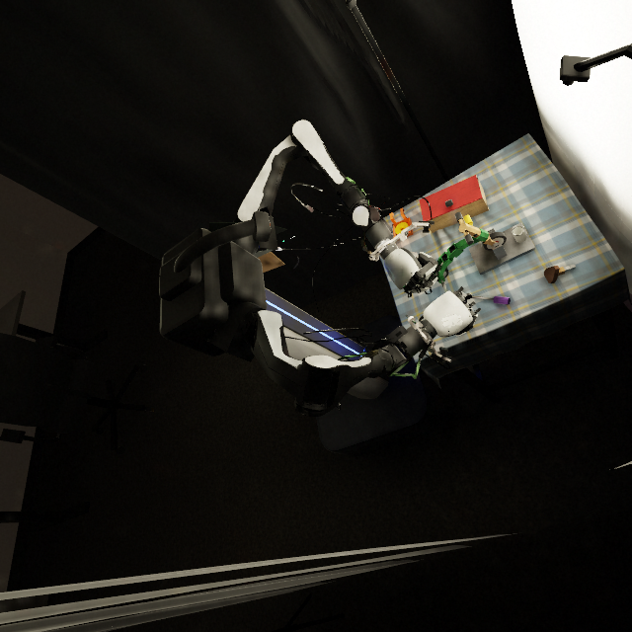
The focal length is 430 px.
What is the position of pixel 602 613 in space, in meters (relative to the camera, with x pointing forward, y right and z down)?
(1.313, 0.880, 0.913)

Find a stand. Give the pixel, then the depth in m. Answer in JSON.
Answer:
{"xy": [480, 256], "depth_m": 1.130}

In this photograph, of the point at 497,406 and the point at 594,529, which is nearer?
the point at 594,529

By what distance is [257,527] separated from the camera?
7.032 ft

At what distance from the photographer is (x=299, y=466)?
2126mm

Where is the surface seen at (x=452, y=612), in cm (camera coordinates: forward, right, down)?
(153.8, 49.2, 106.7)

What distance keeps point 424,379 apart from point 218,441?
4.526 feet

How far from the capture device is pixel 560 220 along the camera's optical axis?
105.3cm

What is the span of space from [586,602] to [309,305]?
5.658 ft

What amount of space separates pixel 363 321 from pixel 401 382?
1.855 ft

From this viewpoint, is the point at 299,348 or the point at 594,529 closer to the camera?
the point at 299,348

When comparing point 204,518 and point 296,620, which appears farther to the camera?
point 204,518

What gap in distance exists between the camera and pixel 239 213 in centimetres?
113.6

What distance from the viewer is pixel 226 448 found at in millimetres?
2450

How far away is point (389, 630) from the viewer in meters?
1.636

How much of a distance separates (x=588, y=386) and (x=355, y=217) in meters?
1.109

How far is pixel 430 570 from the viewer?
5.344 feet

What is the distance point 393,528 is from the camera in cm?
176.0
